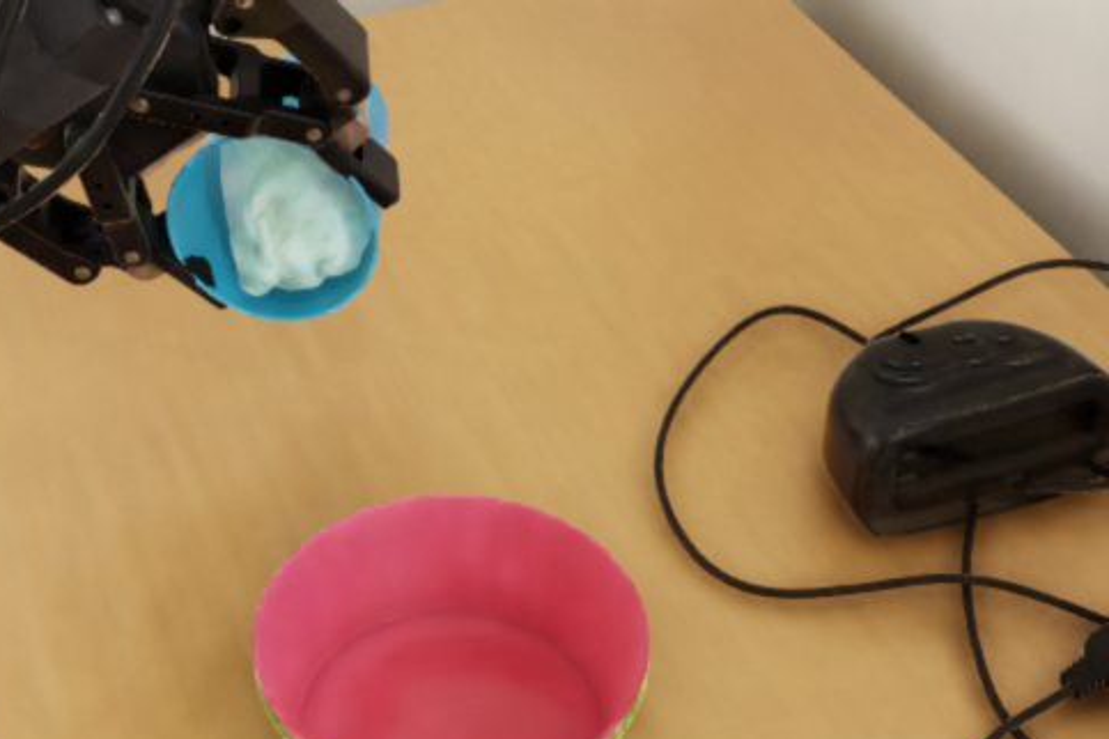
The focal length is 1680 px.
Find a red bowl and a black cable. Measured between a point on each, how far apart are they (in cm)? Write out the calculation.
Red bowl: pixel (444, 685), depth ~ 54.3 cm
Black cable: pixel (1094, 675), depth ~ 52.9 cm
Gap across the image ~ 20.5 cm
Depth gap = 54.3 - 52.9 = 1.4 cm
Straight-line distance = sqrt(gap across the image**2 + depth gap**2) = sqrt(20.5**2 + 1.4**2) = 20.5 cm
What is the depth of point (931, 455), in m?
0.58
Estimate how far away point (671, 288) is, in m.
0.71
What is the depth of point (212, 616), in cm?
58.0
